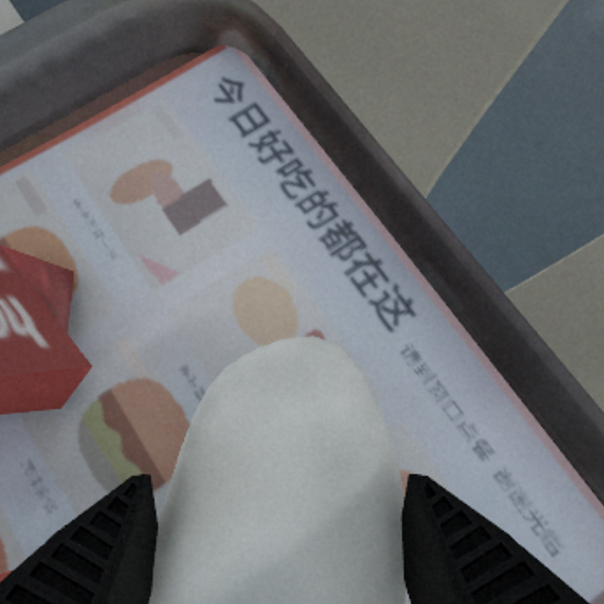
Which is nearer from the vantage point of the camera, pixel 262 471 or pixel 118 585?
pixel 118 585

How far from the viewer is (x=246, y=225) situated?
19.3 centimetres

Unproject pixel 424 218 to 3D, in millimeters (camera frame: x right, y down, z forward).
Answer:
(46, -32, 183)

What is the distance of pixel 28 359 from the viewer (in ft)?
0.441

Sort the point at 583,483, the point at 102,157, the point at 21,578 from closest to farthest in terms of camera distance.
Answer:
the point at 21,578 → the point at 583,483 → the point at 102,157

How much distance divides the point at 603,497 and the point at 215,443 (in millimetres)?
153

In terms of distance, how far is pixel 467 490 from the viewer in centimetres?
16.9

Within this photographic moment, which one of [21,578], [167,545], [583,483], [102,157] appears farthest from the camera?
[102,157]

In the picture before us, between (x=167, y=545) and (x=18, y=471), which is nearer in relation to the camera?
(x=167, y=545)

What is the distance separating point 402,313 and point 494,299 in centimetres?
3.3

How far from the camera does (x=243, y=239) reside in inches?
7.51

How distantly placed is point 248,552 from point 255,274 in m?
0.109

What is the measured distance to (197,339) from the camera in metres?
0.177

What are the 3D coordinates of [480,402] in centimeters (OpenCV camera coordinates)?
(6.8, 4.0, 17.9)

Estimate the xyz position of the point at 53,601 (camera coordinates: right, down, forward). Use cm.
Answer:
(-4.4, 5.3, 7.4)

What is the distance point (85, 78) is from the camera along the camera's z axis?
204 millimetres

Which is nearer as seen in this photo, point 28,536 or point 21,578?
point 21,578

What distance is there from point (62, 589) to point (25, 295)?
88mm

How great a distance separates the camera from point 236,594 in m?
0.100

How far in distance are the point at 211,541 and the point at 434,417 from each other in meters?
0.103

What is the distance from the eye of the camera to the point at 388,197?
0.192 m

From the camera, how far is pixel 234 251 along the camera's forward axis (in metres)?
0.189

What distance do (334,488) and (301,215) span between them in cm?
12.0
